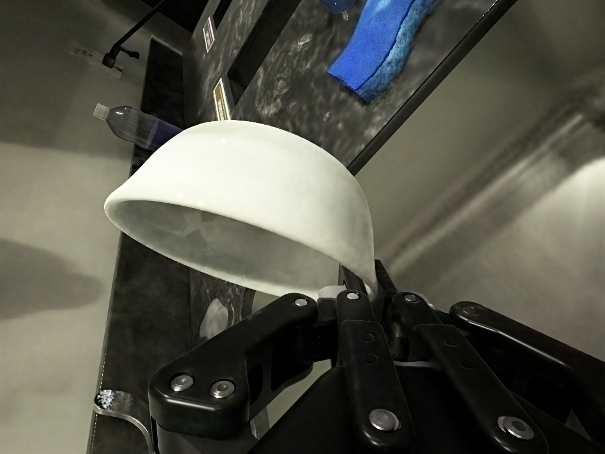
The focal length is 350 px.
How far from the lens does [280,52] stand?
0.504 meters

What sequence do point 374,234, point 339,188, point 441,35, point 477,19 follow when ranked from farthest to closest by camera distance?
1. point 374,234
2. point 441,35
3. point 477,19
4. point 339,188

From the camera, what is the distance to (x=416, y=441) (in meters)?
0.071

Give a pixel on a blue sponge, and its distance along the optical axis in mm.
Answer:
(357,69), 303 mm

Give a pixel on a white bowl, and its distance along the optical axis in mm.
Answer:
(200, 203), 99 mm

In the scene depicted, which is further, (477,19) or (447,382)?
(477,19)

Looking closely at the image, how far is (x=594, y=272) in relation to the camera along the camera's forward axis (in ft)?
0.886

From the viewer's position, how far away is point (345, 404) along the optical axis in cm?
7.9

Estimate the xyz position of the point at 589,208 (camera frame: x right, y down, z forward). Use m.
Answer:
(0.236, -0.015, 0.283)

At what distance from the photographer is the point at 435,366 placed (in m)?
0.089

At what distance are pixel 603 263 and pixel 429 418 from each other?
0.280 metres

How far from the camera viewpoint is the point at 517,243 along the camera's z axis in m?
0.318

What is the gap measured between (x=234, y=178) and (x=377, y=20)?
26.9 cm

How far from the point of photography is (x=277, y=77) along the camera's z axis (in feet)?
1.593

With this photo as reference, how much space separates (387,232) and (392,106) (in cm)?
14.7

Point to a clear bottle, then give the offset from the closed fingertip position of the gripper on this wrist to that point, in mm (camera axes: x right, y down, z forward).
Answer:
(148, 125), offset (-289, -197, 419)

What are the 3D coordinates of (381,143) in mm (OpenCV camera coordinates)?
(69, -72, 298)

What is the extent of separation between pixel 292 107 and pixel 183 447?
1.308 feet

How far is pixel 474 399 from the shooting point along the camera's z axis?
7.4 cm

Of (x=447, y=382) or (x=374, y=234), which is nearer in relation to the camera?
(x=447, y=382)
